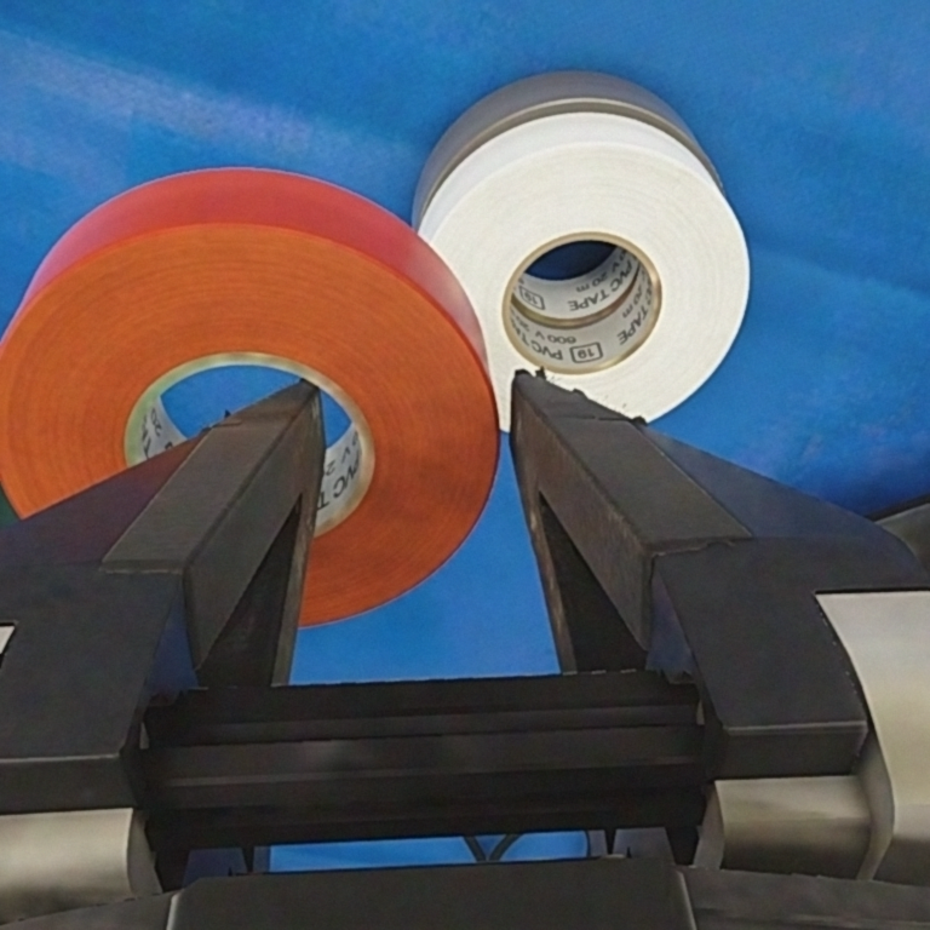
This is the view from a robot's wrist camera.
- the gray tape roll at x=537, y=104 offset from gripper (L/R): Right by 3 centimeters.
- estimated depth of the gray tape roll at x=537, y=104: 22 centimeters.
